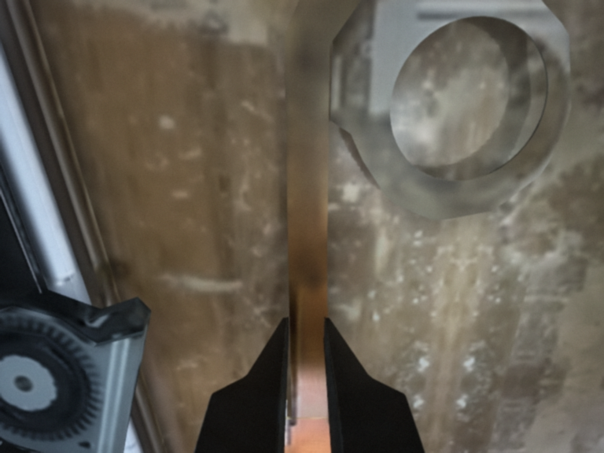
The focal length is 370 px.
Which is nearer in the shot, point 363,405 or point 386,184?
point 363,405

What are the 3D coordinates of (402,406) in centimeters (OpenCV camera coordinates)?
(1.7, 3.0, 6.1)

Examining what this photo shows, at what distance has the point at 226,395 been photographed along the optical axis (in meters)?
0.063

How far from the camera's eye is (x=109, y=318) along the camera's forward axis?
3.47 inches

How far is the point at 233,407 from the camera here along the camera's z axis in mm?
61

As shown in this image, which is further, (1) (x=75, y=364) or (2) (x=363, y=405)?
(1) (x=75, y=364)

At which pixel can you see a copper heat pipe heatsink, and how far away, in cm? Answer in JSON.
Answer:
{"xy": [366, 83], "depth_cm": 7.8}

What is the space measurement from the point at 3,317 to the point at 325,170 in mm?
84

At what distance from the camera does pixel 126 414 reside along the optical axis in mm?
96

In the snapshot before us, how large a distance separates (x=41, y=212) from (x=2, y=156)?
14 millimetres

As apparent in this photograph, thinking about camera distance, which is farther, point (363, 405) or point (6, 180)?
point (6, 180)

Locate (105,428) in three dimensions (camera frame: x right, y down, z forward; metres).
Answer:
(-0.053, 0.054, 0.098)

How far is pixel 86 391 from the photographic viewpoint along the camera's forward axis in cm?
9.4

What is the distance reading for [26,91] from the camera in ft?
0.267

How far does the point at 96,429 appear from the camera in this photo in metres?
0.099

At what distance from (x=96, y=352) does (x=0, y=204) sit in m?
0.042

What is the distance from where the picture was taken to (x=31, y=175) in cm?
8.3

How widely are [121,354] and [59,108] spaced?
0.202 feet
